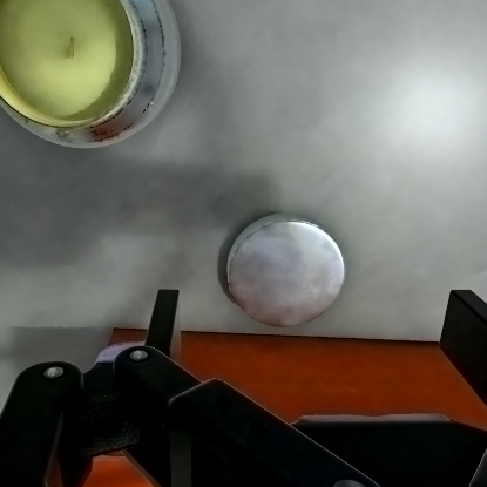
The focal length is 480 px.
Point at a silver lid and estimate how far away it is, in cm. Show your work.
Position in the image: (277, 283)
Edges: (227, 269), (345, 269)
Size in the image = 345 - 227 = 118 px
Real size: about 6.3 cm
Depth = focal length * real size / size in the image = 480 * 6.3 / 118 = 25.6 cm
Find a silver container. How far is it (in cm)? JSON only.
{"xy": [72, 60], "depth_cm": 19.0}
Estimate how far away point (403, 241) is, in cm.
26.7
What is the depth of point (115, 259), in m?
0.271
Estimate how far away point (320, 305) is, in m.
0.267
